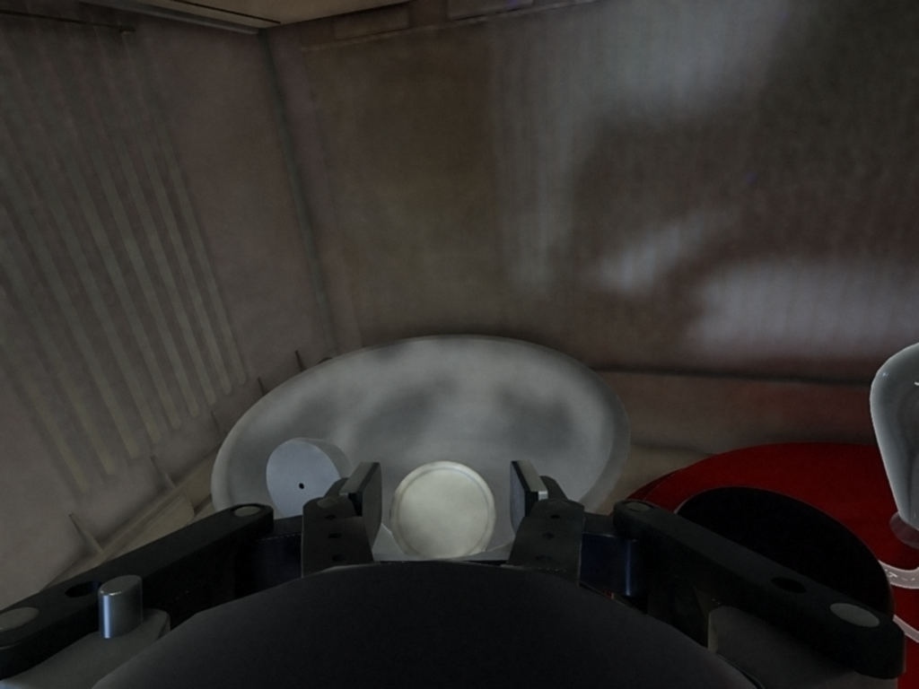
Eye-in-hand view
The straight-line distance between the gripper tips and the surface at [188, 48] is 0.233 metres.
In the wrist camera view, aligning the jaws with the surface at [159, 118] takes a move of 0.131 metres left and 0.149 metres up.
In the tool frame, the up-or-down offset from the tool line to the surface at [389, 395] is 0.012 metres up.
The horizontal offset in the image from the tool tip to the surface at [389, 395] is 0.040 metres left.
